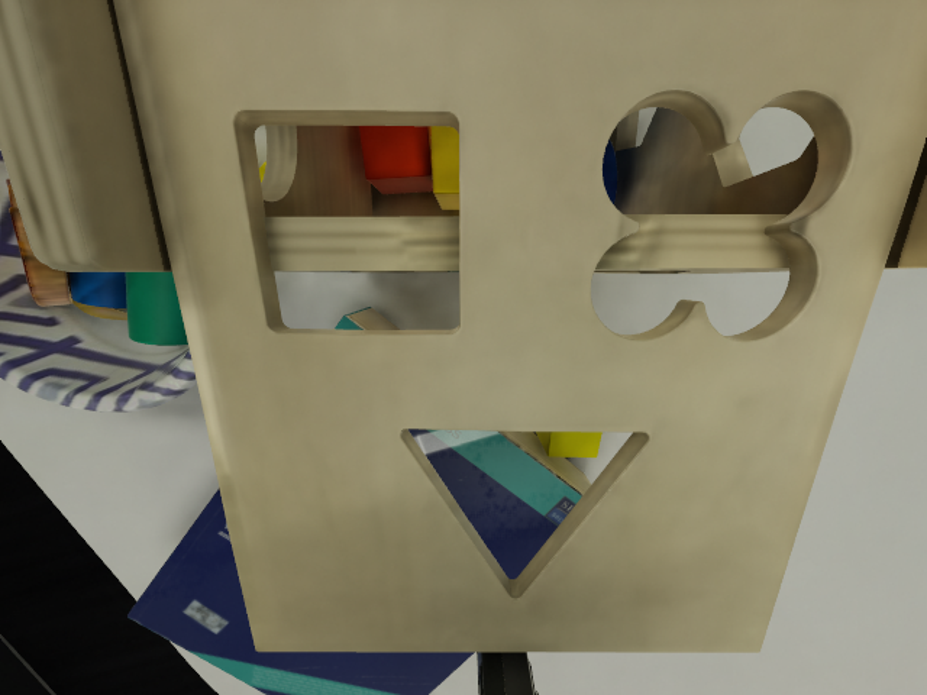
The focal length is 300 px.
I need to move sideways to line up with pixel x=803, y=552, and the move is 24.4 centimetres to the right.
The TCP must translate sideways to align with pixel x=287, y=300, by 11.7 centimetres to the left.
The gap from the gripper tips to pixel x=452, y=204 is around 16.2 centimetres.
